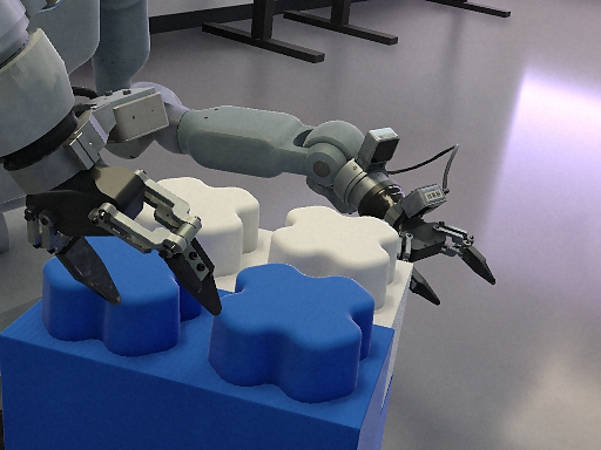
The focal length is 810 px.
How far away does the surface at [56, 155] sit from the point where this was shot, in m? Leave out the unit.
0.47
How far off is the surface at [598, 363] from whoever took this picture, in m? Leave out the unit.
1.54
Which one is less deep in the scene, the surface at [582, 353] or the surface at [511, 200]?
surface at [582, 353]
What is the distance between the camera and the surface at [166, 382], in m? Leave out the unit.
0.64
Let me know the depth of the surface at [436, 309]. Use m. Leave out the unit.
1.67
